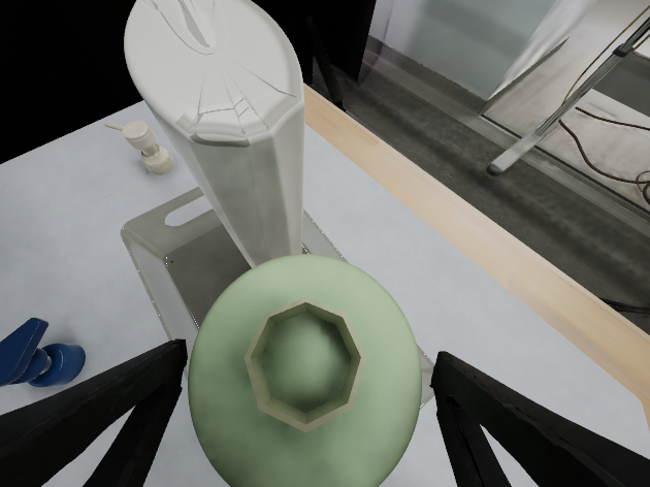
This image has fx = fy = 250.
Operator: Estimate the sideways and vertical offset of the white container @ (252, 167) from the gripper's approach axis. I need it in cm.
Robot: left 1.8 / up 6.5
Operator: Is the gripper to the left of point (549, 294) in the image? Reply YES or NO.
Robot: YES
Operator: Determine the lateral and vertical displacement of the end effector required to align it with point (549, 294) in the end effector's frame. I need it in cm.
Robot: right 28.3 / down 9.3
